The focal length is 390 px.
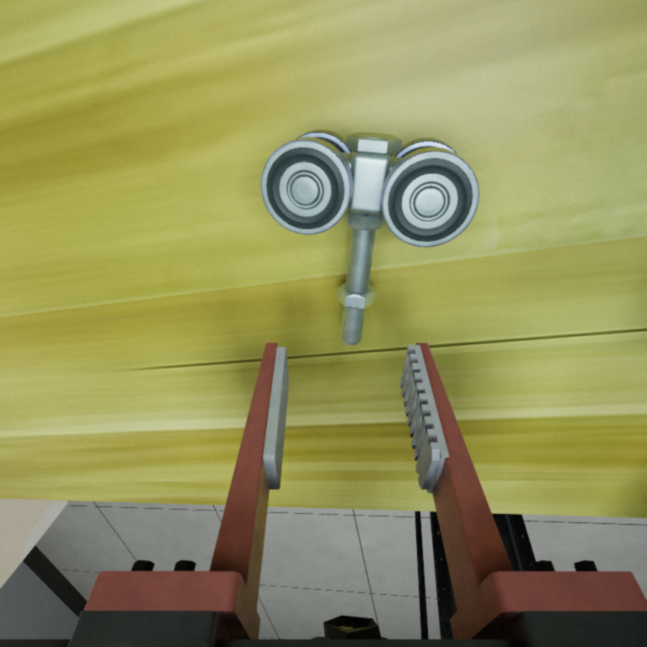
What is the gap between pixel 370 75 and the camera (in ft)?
0.52

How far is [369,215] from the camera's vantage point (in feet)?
0.53

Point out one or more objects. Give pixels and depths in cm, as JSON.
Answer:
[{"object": "silver pulley", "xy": [419, 198], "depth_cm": 14.0}]

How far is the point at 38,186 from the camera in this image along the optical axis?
0.21m

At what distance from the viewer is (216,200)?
19.6cm

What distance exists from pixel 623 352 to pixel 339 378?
155 millimetres

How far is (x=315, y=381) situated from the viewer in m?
0.25

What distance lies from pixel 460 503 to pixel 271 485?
0.164ft

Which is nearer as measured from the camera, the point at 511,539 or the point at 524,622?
the point at 524,622

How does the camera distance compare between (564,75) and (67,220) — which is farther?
(67,220)

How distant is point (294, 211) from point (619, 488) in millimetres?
277

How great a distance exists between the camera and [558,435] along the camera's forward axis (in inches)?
9.50

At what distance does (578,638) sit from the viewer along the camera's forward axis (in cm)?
6.4

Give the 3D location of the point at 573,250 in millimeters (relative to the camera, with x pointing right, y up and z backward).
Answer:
(118, 34, -183)

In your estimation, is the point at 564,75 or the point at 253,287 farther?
the point at 253,287

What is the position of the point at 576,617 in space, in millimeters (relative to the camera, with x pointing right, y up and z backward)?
(43, -50, -66)

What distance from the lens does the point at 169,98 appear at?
17.5 centimetres

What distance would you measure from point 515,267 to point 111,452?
1.071ft
